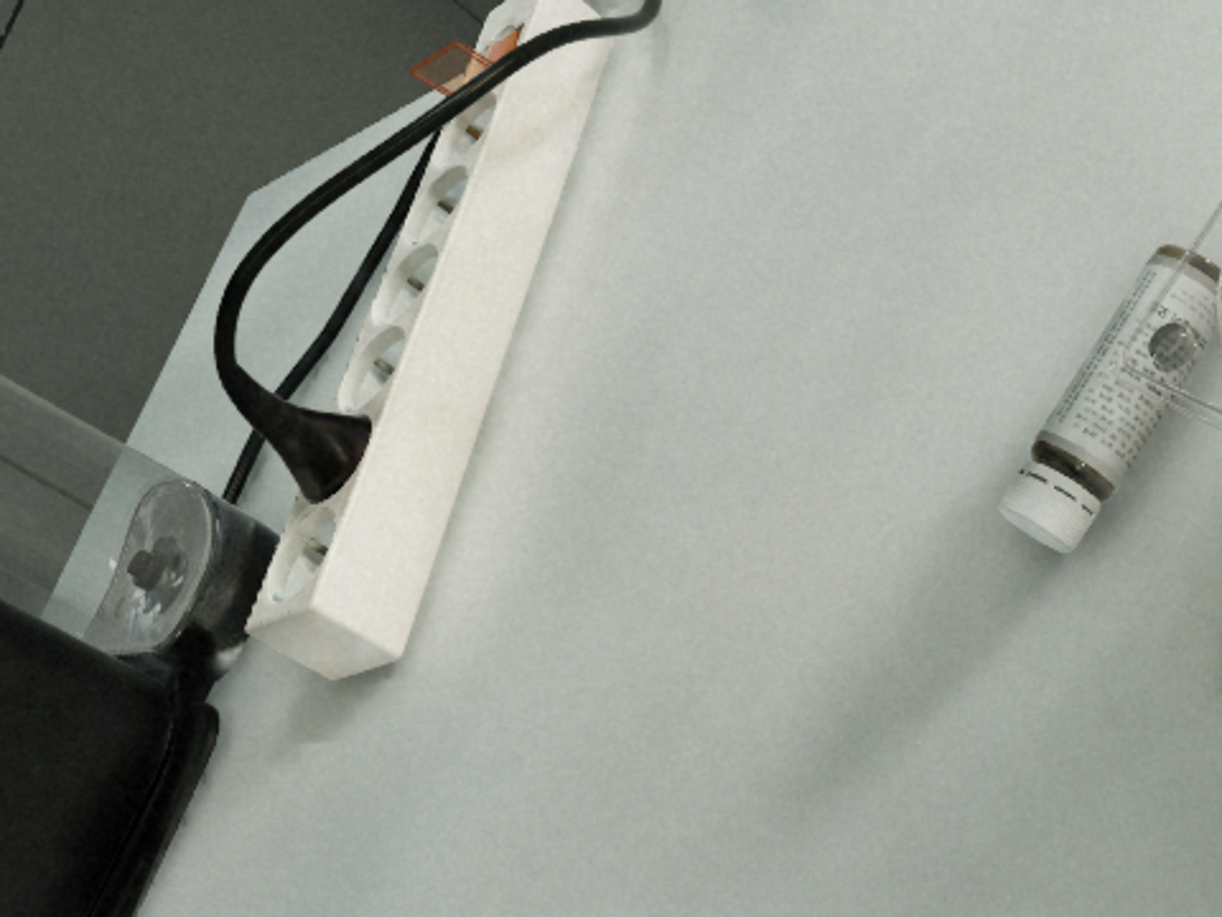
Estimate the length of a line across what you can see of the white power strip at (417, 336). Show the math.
Physical size ≈ 6.0 cm
Edges: (366, 316), (501, 369)
Apparent size = √((501 − 366)² + (369 − 316)²) = 145 px
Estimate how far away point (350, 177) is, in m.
0.65
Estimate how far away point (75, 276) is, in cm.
188.6
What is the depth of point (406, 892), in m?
0.59
